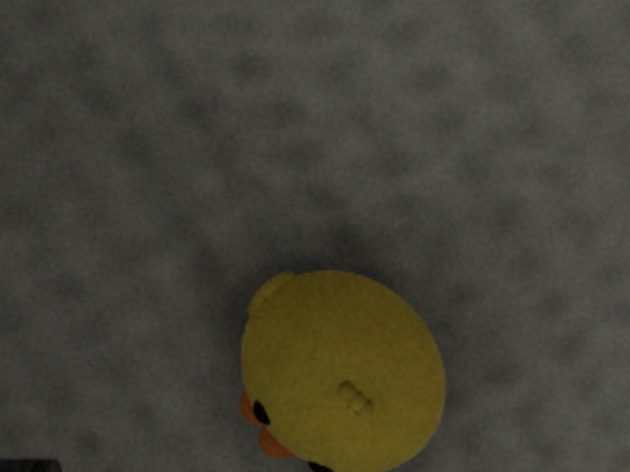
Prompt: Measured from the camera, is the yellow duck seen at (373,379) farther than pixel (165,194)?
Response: No

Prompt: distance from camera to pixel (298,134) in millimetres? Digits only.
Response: 226

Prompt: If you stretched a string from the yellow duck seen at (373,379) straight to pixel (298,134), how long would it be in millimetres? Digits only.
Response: 49

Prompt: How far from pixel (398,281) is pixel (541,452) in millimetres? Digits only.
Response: 40

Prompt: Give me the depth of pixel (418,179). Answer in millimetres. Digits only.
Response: 227

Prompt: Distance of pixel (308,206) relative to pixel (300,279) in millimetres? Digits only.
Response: 22

